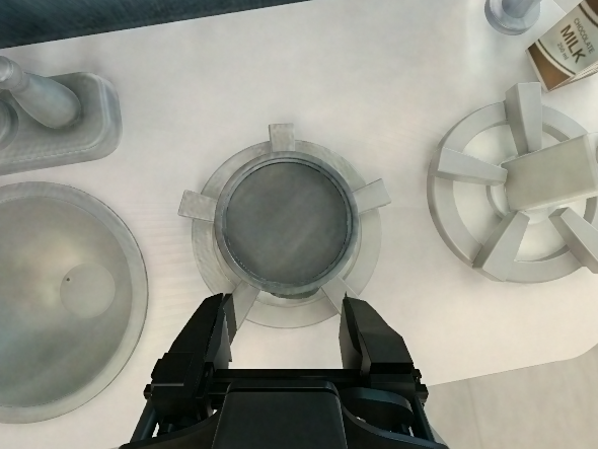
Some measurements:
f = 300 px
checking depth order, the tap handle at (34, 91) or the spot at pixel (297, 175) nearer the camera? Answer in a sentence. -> The spot at pixel (297, 175) is in front.
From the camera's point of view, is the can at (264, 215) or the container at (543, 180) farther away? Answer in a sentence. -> The container is deeper.
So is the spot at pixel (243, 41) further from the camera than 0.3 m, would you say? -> No.
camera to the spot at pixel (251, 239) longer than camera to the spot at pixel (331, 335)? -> No.
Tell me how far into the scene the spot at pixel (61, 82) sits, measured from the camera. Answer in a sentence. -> I'd estimate 0.204 m.
